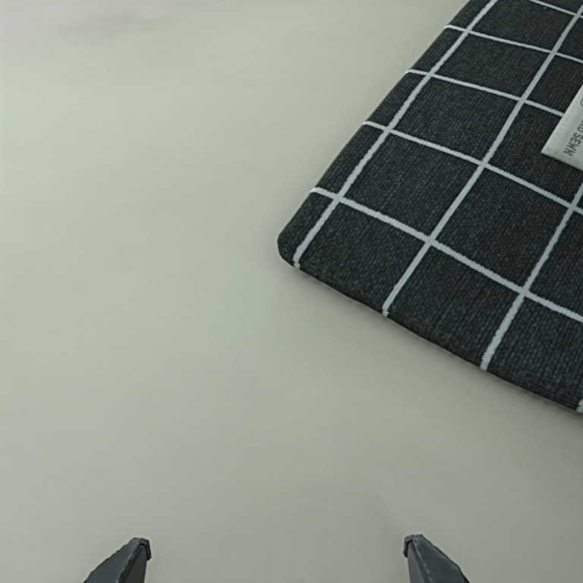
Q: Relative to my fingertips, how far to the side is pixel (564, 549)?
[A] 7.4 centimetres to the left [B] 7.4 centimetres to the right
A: [B] 7.4 centimetres to the right
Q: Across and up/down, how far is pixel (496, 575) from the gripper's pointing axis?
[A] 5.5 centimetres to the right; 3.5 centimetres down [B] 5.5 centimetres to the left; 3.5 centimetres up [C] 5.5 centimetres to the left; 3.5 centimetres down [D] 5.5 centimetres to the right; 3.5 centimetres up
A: [A] 5.5 centimetres to the right; 3.5 centimetres down
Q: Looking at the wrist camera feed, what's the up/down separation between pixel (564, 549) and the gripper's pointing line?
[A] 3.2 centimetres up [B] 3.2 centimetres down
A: [B] 3.2 centimetres down
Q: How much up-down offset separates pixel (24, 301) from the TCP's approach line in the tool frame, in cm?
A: 0.6 centimetres up
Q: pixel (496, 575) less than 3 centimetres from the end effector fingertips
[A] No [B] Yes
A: [A] No
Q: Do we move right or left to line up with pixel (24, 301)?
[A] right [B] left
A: [B] left
